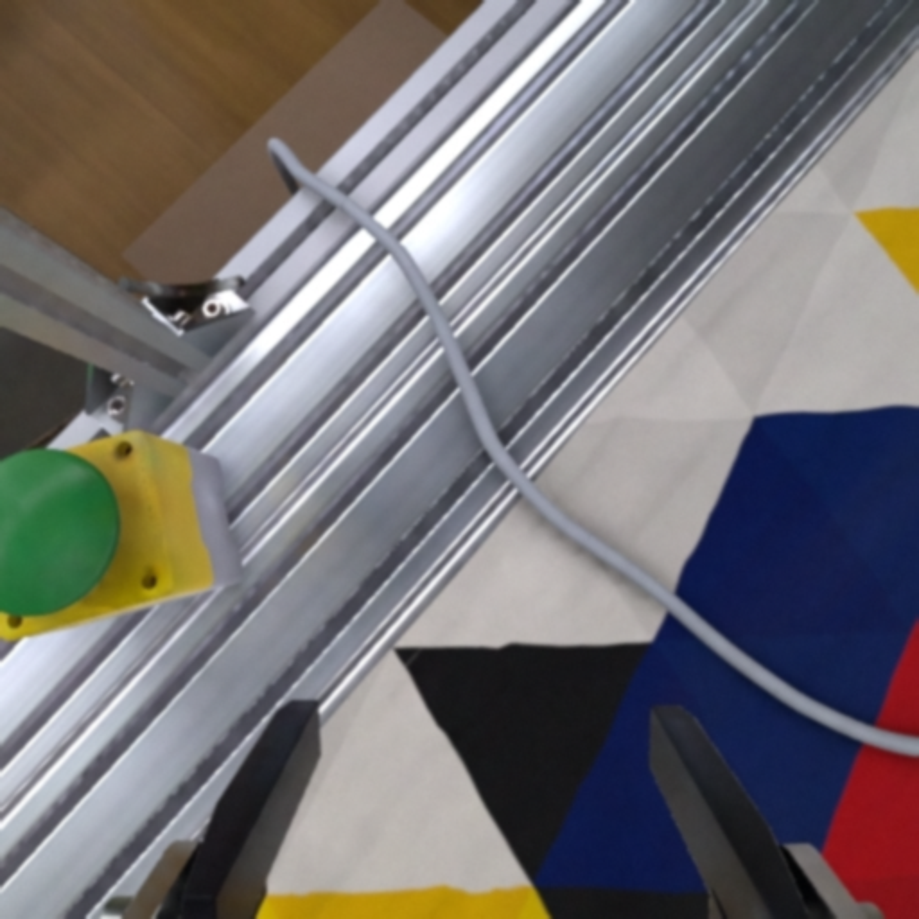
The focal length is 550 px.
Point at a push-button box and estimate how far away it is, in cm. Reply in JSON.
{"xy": [101, 542], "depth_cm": 19.5}
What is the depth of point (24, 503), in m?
0.192
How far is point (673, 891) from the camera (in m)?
0.245
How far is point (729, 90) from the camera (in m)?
0.315
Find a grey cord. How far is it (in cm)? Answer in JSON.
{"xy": [455, 359], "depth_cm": 26.2}
